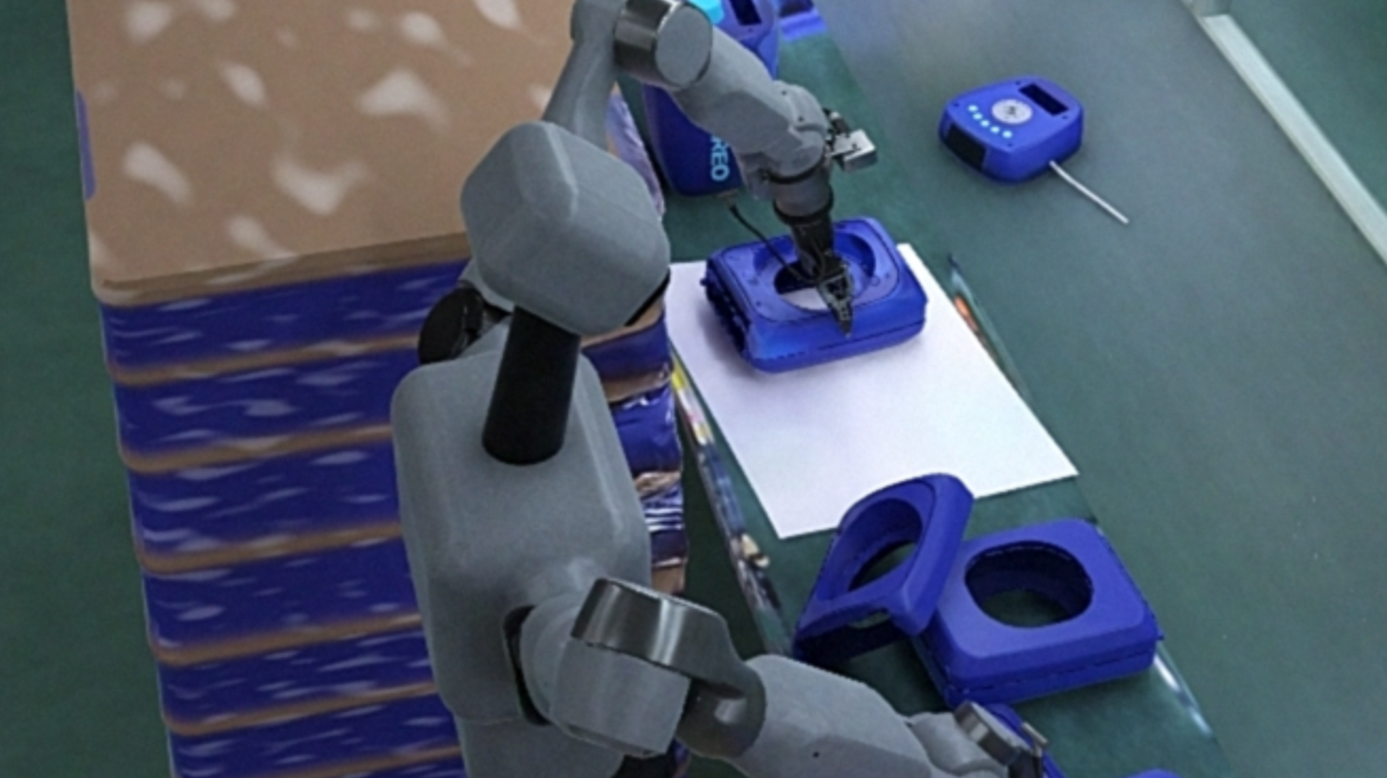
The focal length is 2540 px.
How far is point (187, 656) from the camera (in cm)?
277.4
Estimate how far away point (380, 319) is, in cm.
271.1
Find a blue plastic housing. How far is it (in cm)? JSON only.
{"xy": [1105, 634], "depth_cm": 251.6}
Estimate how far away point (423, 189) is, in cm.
273.6
